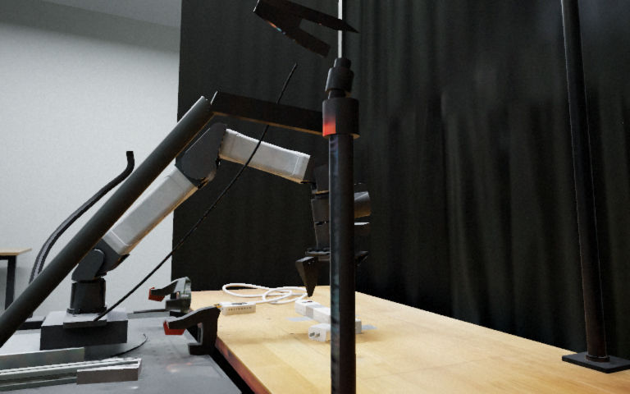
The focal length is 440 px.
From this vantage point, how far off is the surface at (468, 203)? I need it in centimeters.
112.6
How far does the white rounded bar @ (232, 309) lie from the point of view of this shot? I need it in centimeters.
111.7
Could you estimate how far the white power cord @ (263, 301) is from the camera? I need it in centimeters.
124.8
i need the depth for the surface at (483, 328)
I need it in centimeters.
101.4
